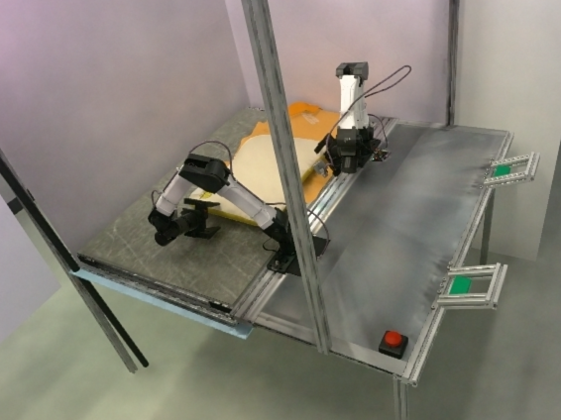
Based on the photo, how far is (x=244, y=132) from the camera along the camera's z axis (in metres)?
2.337

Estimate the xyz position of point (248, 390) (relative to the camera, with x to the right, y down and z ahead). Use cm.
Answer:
(-13.8, 77.9, 213.0)

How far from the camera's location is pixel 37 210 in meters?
1.688

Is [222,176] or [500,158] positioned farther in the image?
[500,158]

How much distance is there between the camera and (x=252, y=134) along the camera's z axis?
226.6cm

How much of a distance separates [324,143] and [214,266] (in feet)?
2.012

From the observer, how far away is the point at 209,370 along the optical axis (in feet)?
7.363

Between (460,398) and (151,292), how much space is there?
4.138ft

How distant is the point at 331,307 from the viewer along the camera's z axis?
1425 millimetres

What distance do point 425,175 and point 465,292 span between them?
1.937 ft

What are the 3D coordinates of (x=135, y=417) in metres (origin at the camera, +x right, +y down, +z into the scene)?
(-0.622, 0.889, 2.130)

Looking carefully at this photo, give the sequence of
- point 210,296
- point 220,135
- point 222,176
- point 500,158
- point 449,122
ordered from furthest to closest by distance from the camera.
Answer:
point 220,135 → point 449,122 → point 500,158 → point 210,296 → point 222,176

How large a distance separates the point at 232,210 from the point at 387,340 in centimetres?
73.4

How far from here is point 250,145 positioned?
2.065 meters

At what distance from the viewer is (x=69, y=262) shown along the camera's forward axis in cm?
184.5

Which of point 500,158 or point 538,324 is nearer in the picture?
point 500,158

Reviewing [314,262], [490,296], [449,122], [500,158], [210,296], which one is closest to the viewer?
[314,262]

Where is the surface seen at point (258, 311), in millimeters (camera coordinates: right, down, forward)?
(-66, 300, 1464)

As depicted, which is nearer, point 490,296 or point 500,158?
point 490,296

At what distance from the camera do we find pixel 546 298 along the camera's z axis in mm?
2215

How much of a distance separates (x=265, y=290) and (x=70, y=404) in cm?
130.3

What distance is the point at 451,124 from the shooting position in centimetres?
204.4

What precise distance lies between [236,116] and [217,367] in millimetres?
1208
